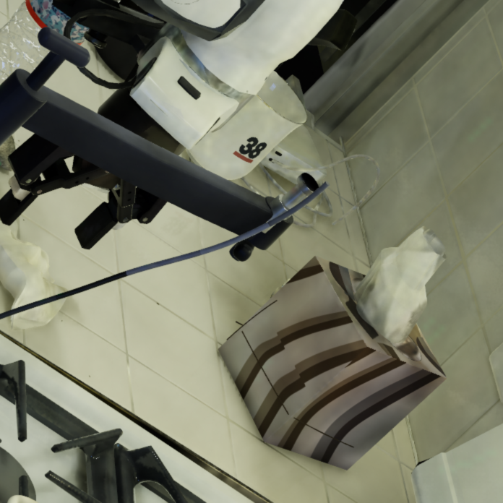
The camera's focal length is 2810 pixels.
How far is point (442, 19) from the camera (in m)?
3.040
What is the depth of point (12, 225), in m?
2.305
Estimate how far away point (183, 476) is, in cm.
226.2
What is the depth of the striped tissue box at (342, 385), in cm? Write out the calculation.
Actual size ≈ 15.6 cm
Edges: (266, 302), (386, 433)
Size in the image = √((386 - 266)² + (433 - 302)²) = 178 px
Distance from the camera = focal length · actual size / size in the image = 2810 · 15.6 / 178 = 246.3 cm
